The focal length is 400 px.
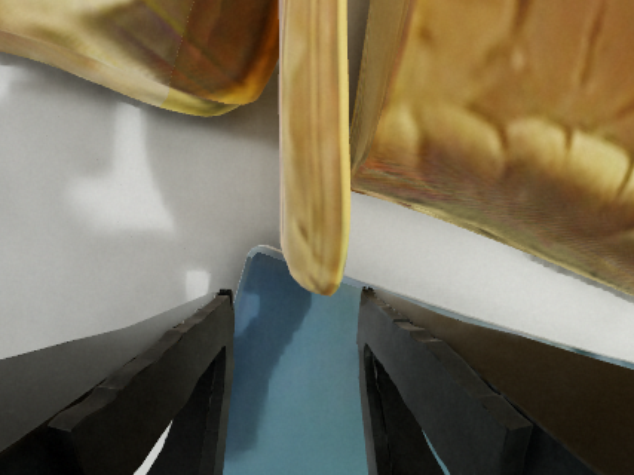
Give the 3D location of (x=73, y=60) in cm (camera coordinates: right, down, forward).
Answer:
(-8.4, -6.0, 11.2)

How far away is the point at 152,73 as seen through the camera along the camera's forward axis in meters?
0.096

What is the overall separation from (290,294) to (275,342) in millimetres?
15

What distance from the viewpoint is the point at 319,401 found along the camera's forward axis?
0.118 m

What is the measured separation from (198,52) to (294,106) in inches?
1.82

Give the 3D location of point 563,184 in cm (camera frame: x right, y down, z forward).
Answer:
(6.1, -1.1, 8.6)

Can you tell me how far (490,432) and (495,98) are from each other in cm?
6.5

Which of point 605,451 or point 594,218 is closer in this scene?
point 605,451

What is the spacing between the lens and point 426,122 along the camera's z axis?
7.7 cm

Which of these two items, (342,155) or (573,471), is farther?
(342,155)

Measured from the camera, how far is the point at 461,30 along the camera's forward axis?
0.210 ft

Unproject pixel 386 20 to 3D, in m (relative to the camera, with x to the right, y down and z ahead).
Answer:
(0.020, -0.060, 0.099)

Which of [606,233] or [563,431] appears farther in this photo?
[606,233]

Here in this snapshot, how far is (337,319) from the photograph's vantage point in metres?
0.117

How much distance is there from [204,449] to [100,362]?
0.038 meters

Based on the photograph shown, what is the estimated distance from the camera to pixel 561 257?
5.19 inches

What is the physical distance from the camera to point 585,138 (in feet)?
0.248

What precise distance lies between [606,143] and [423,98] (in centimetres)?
4.7

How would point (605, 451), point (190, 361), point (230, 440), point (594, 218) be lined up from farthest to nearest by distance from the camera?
1. point (230, 440)
2. point (594, 218)
3. point (190, 361)
4. point (605, 451)

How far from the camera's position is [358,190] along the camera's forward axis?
134 millimetres

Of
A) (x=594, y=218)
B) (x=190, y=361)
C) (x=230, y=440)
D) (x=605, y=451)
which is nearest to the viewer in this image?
(x=605, y=451)

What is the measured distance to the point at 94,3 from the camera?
82 millimetres

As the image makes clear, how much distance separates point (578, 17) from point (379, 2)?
68 mm
